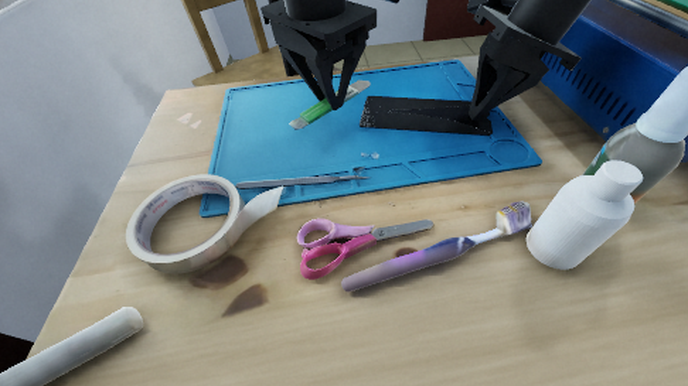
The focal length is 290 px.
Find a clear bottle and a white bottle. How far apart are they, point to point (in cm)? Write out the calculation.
Clear bottle: pixel (666, 126), depth ~ 19.7 cm
White bottle: pixel (559, 224), depth ~ 20.9 cm
Difference across the image ~ 9.3 cm
Depth difference = 20.9 - 19.7 = 1.2 cm
Distance = sqrt(difference across the image**2 + depth difference**2) = sqrt(9.3**2 + 1.2**2) = 9.4 cm
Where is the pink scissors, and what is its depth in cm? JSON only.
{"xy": [348, 232], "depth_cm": 26.1}
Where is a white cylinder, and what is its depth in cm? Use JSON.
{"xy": [44, 362], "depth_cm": 19.6}
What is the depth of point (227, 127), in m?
0.377
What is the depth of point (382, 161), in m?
0.324
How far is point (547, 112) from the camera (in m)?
0.374
